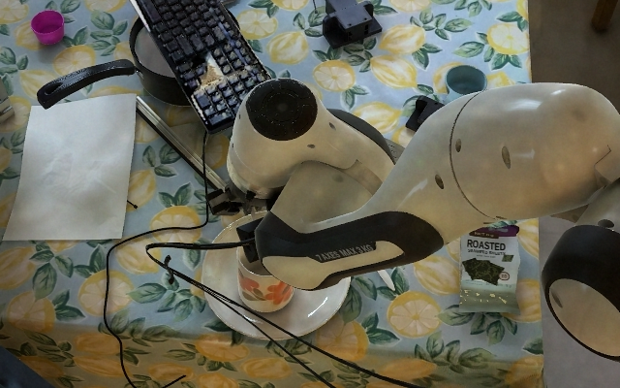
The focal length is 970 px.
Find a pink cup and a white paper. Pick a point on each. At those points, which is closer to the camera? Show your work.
Pink cup: pixel (47, 24), depth ≈ 173.4 cm
White paper: pixel (62, 205), depth ≈ 151.9 cm
Compare the depths: 151.9 < 173.4
Answer: white paper
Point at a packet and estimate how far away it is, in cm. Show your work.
Pixel: (500, 253)
Edges: (460, 269), (518, 269)
Apparent span = 518 − 460 = 58 px
Real span ≈ 8.3 cm
Depth = focal length × real span ÷ apparent span = 970 × 8.3 ÷ 58 = 138.8 cm
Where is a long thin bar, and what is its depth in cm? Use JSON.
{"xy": [190, 141], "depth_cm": 157.7}
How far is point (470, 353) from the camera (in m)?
1.382
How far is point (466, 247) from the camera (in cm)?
143.9
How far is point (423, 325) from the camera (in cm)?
140.6
